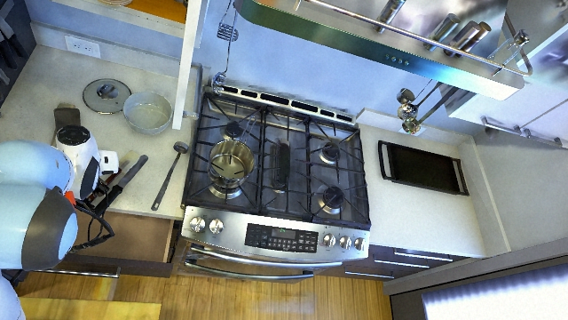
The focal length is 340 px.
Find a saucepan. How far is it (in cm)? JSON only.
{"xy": [237, 147], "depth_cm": 131.3}
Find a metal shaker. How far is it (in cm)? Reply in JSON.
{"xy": [452, 23], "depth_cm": 72.4}
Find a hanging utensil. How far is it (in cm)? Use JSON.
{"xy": [411, 110], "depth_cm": 131.2}
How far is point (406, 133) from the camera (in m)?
1.842
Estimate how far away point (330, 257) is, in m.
1.359
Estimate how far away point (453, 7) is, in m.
0.792
